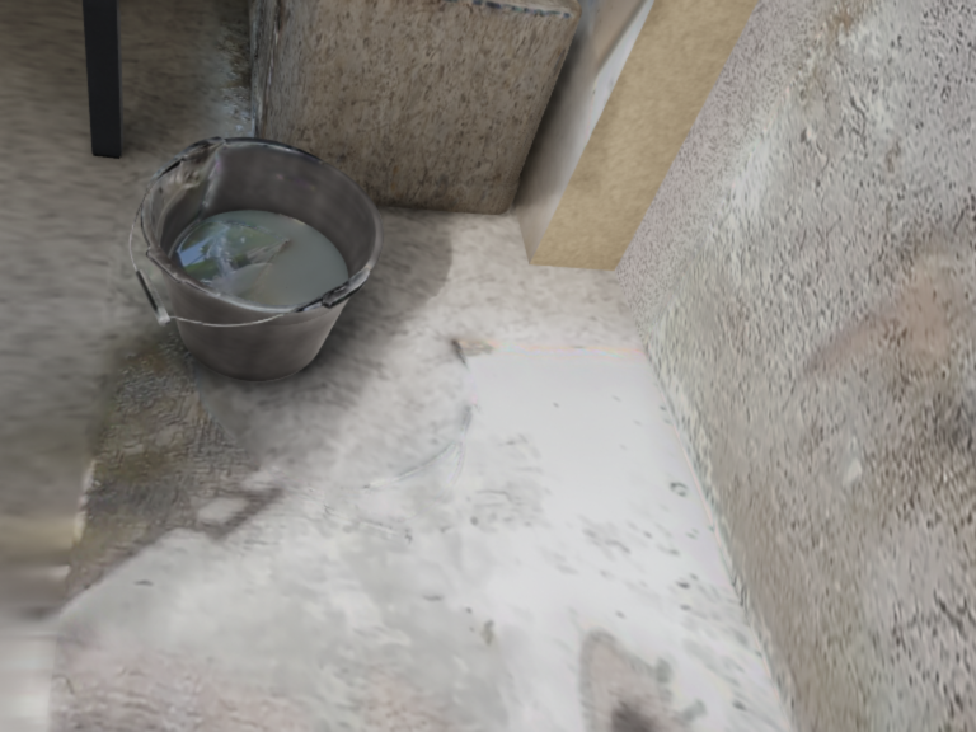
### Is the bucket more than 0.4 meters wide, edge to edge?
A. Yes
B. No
B.

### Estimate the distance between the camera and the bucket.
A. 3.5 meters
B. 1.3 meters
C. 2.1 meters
B.

